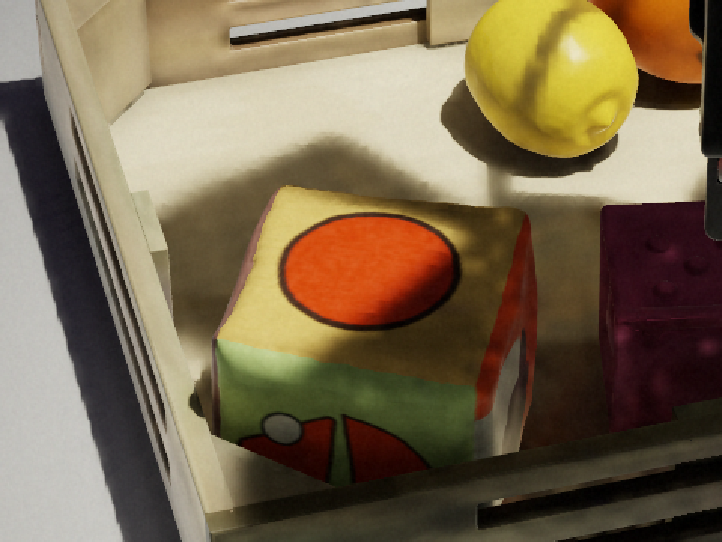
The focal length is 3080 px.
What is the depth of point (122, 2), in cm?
103.3
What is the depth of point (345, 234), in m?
0.881
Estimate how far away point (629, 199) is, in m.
1.022
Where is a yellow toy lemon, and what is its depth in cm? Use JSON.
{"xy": [531, 65], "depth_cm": 101.0}
